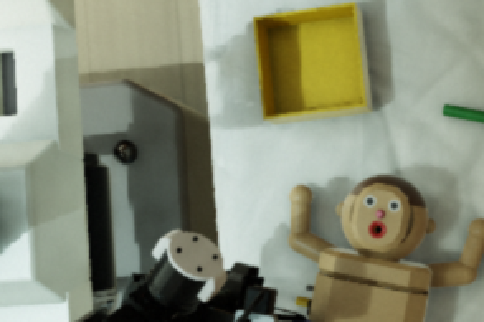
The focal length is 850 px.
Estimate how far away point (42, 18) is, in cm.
111.1
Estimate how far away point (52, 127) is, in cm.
111.1
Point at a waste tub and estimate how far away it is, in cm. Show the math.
Location: (327, 76)
Edge pixels: (306, 8), (318, 118)
Size in the image = √((318 - 306)² + (118 - 8)²) = 111 px
Physical size ≈ 13.5 cm
Distance from the camera = focal length × physical size / size in the image = 850 × 13.5 / 111 = 103.4 cm
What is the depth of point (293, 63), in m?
1.08
